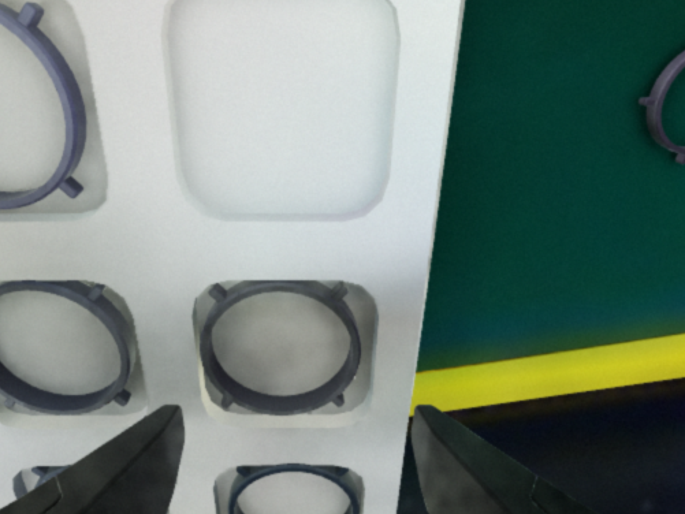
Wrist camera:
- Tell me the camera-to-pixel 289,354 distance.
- ~15.4 cm.
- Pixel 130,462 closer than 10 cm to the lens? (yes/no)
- Yes.
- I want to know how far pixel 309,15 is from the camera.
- ~11.8 cm.
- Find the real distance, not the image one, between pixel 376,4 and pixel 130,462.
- ~10.6 cm.
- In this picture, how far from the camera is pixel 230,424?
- ~15.7 cm.
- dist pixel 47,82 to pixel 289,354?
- ~9.4 cm.
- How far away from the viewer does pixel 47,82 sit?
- ~11.8 cm.
